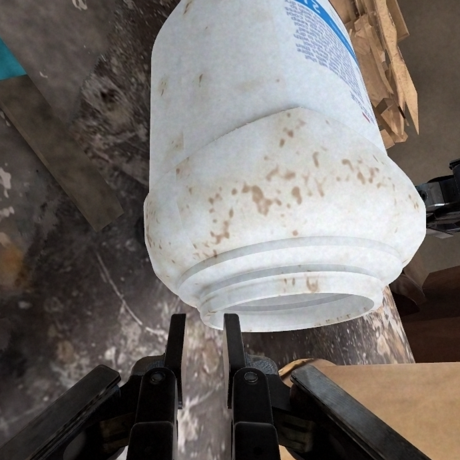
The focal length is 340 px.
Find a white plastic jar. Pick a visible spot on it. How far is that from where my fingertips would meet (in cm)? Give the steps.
Where the fingertips would meet: at (204, 329), depth ≈ 16.2 cm
White plastic jar: at (279, 222), depth ≈ 11.6 cm
Ahead = object depth − fingertip depth = 11.6 − 16.2 = -4.6 cm
Right of the fingertips ≈ 2.5 cm
Down from the fingertips ≈ -4.7 cm
Total distance = √(ahead² + right² + down²) = √((-4.6)² + 2.5² + (-4.7)²) = 7.0 cm
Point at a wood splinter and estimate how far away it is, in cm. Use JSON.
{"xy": [366, 24], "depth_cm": 76.3}
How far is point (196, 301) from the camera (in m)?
0.17
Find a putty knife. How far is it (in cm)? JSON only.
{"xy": [52, 132], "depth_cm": 16.1}
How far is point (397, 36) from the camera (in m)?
0.92
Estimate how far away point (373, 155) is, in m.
0.12
